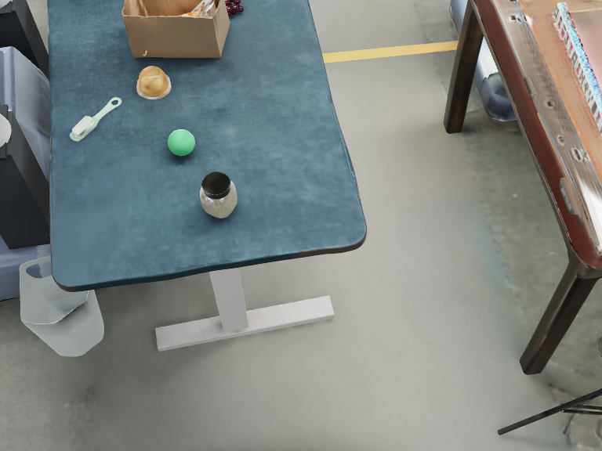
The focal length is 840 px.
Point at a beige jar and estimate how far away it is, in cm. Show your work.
Location: (208, 204)
Opposite edges: (202, 204), (236, 197)
Size in pixels = √((236 - 202)² + (204 - 197)²) = 35 px
Physical size ≈ 8.0 cm
Distance from the camera = focal length × physical size / size in pixels = 840 × 8.0 / 35 = 192.0 cm
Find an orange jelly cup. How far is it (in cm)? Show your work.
Location: (150, 89)
Opposite edges: (153, 65), (153, 99)
Size in pixels = 99 - 65 = 34 px
Physical size ≈ 8.5 cm
Distance from the camera = focal length × physical size / size in pixels = 840 × 8.5 / 34 = 210.0 cm
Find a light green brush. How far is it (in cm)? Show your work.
Location: (85, 124)
Opposite edges: (71, 139), (117, 97)
Size in pixels = √((117 - 71)² + (139 - 97)²) = 62 px
Physical size ≈ 16.4 cm
Distance from the camera = focal length × physical size / size in pixels = 840 × 16.4 / 62 = 222.2 cm
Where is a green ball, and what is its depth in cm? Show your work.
Location: (179, 142)
Opposite edges: (167, 142), (195, 142)
Size in pixels = 195 - 167 = 28 px
Physical size ≈ 6.5 cm
Distance from the camera = focal length × physical size / size in pixels = 840 × 6.5 / 28 = 195.0 cm
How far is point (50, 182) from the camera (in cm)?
201.8
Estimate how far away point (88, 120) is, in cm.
209.2
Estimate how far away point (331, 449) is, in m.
2.42
